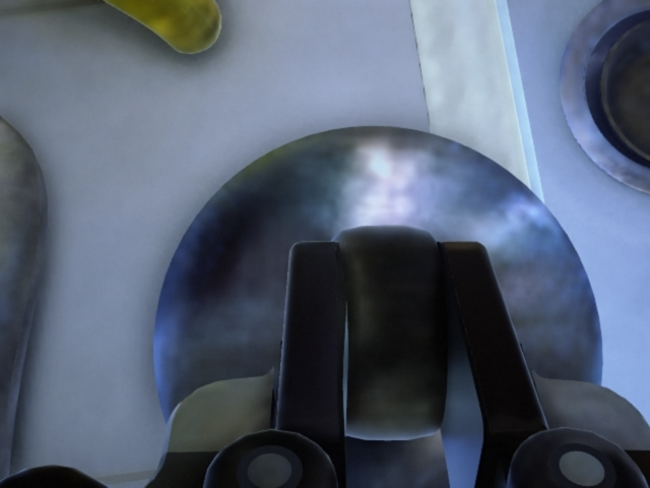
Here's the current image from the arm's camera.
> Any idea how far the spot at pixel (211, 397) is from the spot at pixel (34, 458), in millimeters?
95 millimetres
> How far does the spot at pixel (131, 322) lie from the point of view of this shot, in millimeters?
165 millimetres
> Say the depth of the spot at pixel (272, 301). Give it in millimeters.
131 millimetres
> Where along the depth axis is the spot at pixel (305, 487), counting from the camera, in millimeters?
67 millimetres
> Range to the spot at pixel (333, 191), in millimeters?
136 millimetres
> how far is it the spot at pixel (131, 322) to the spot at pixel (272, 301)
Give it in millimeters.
48 millimetres
